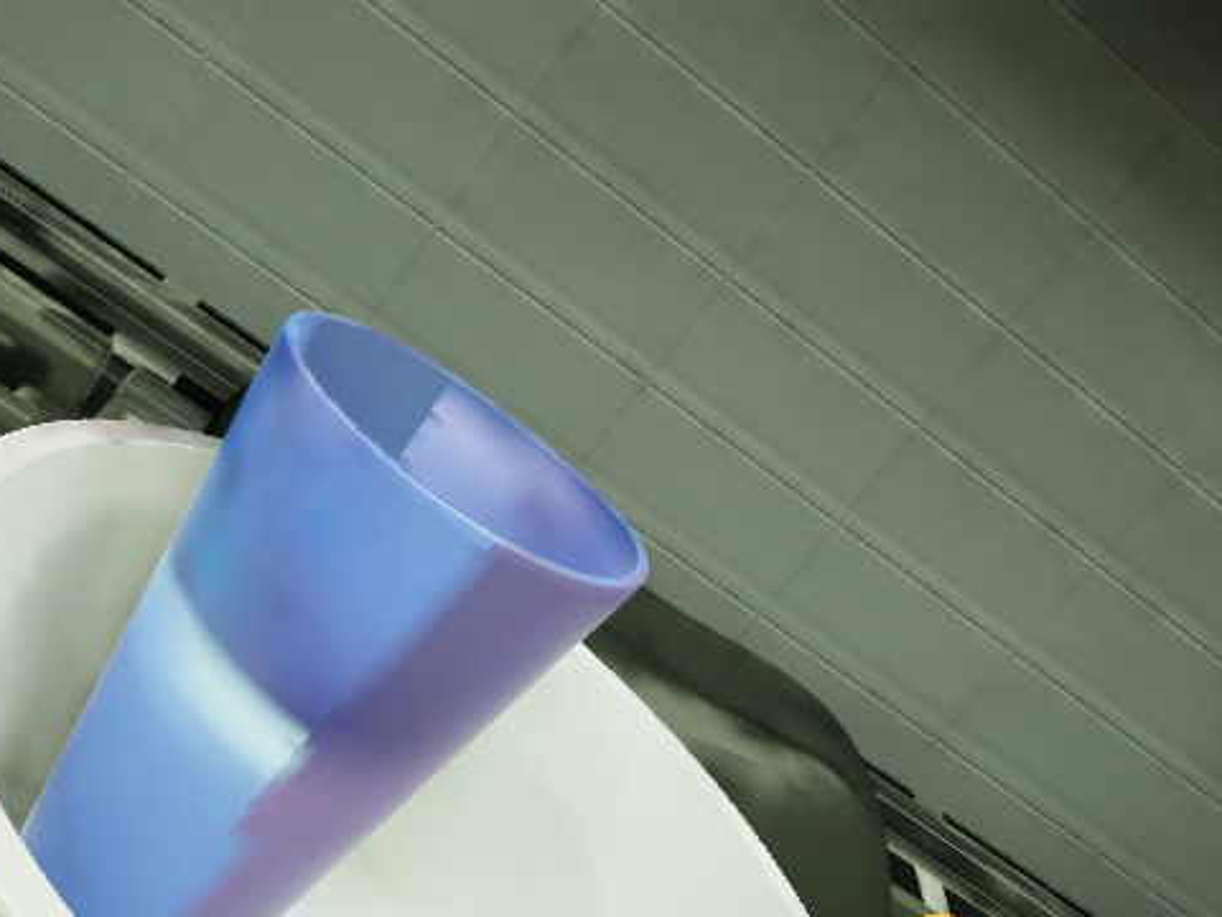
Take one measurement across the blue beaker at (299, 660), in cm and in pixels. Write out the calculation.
Actual size ≈ 5.4 cm
Edge pixels: (149, 583), (465, 746)
Apparent size = √((465 - 149)² + (746 - 583)²) = 356 px
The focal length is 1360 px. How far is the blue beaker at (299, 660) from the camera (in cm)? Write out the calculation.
Distance = focal length · actual size / apparent size = 1360 · 5.4 / 356 = 20.6 cm
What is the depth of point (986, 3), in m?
0.476
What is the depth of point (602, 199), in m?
0.490
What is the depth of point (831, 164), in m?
0.491
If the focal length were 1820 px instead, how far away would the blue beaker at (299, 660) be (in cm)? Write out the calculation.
Distance = focal length · actual size / apparent size = 1820 · 5.4 / 356 = 27.6 cm
